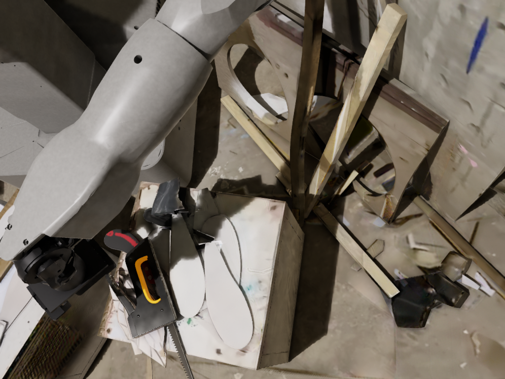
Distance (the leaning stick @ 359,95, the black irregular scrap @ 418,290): 49.4 cm
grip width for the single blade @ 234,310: 6.9 cm
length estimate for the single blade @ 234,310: 18.9 cm
